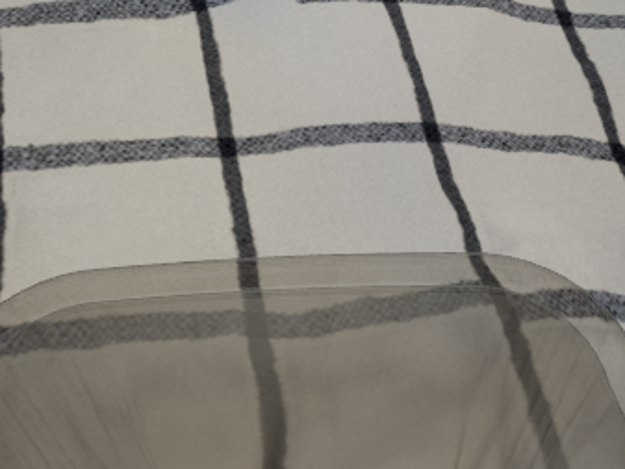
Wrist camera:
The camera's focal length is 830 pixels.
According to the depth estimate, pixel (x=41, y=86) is 22.8 cm from the camera.
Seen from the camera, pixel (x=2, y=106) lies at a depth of 22.4 cm.
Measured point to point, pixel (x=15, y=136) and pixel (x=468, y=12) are 13.5 cm apart.
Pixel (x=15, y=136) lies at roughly 21.9 cm from the camera.
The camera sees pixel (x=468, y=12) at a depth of 24.9 cm.
